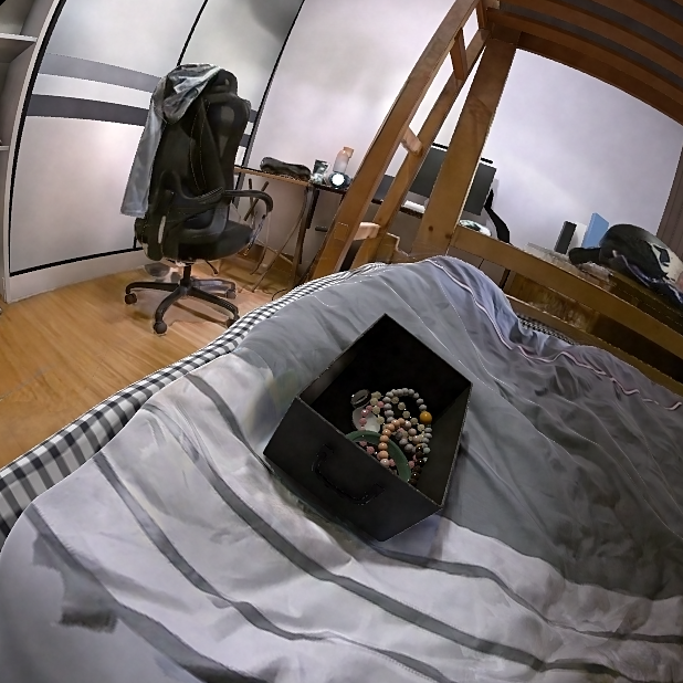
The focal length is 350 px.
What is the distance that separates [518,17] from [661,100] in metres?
0.52

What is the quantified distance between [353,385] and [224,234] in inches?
50.27

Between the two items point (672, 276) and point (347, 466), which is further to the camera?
point (672, 276)

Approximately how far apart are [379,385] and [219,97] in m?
1.34

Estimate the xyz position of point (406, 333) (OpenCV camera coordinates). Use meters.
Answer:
(0.067, -0.009, 0.363)

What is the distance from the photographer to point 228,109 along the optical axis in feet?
3.77

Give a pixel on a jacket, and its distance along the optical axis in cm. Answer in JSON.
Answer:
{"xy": [165, 101], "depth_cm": 97.4}

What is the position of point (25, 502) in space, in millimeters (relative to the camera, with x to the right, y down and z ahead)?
(-221, 104, 157)

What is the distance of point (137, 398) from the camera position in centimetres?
26.3

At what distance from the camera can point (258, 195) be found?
5.022 ft

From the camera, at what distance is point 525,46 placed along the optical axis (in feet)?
2.37

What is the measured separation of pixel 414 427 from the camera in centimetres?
36.6

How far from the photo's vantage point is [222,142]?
3.894 feet

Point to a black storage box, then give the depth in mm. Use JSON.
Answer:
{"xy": [331, 472], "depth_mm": 232}

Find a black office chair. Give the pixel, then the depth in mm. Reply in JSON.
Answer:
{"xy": [170, 229], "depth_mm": 1308}

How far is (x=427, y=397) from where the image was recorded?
1.244 ft

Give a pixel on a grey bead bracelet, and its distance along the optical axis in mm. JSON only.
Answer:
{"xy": [393, 393], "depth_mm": 350}

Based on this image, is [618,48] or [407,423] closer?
[407,423]

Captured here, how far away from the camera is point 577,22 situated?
49.5cm

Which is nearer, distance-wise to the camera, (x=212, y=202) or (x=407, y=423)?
(x=407, y=423)

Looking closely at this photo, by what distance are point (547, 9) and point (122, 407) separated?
117.0cm
